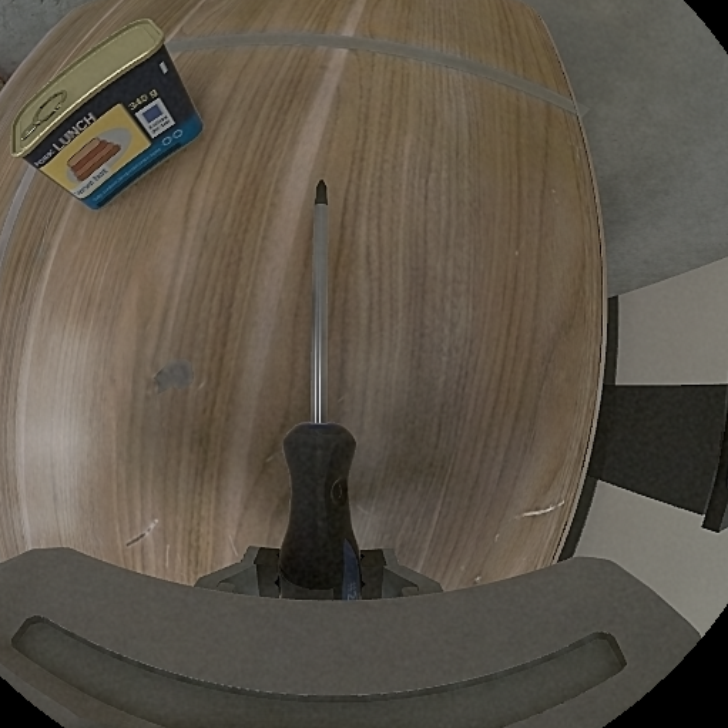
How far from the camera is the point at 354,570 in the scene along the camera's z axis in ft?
0.36

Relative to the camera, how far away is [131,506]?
0.15m

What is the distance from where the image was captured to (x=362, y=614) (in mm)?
73

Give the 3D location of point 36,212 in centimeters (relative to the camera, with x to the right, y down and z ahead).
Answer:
(-25.4, -11.1, 14.6)

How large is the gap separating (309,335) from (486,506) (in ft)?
0.45

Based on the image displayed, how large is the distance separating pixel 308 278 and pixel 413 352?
66 millimetres

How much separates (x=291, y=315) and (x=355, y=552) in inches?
4.50

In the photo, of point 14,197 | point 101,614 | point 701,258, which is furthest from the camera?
point 701,258

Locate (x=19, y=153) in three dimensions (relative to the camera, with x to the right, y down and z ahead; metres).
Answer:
(-0.165, -0.097, 0.070)

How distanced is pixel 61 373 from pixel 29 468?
0.09m

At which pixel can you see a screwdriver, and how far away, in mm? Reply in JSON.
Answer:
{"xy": [318, 539], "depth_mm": 108}

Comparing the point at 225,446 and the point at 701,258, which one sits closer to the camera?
the point at 225,446

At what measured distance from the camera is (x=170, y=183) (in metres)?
0.16

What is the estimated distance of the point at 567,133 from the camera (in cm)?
18.6

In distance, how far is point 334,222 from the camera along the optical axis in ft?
0.55

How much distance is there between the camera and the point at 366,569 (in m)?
0.11

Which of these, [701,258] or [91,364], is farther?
[701,258]

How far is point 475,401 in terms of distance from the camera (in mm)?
171
